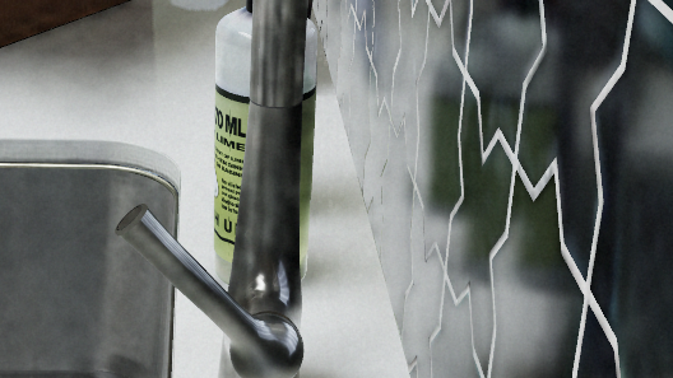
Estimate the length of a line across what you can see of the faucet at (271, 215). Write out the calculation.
Real size ≈ 3.3 cm
Edges: (237, 215), (299, 215)
Size in the image = 299 - 237 = 62 px
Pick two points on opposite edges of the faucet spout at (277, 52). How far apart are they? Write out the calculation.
Real size ≈ 2.7 cm
Edges: (251, 52), (304, 54)
Size in the image = sqrt((304 - 251)^2 + (54 - 52)^2) = 53 px
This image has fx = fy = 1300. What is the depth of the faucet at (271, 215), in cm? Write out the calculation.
Depth = focal length * real size / size in the image = 1300 * 3.3 / 62 = 69.2 cm
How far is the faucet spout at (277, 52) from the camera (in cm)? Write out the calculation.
Depth = focal length * real size / size in the image = 1300 * 2.7 / 53 = 66.2 cm
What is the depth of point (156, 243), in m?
0.580
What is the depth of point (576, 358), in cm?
42.4
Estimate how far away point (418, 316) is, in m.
0.727
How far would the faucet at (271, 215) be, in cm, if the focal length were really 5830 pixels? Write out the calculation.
Depth = focal length * real size / size in the image = 5830 * 3.3 / 62 = 310.3 cm
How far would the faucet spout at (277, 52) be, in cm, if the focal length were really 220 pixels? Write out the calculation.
Depth = focal length * real size / size in the image = 220 * 2.7 / 53 = 11.2 cm
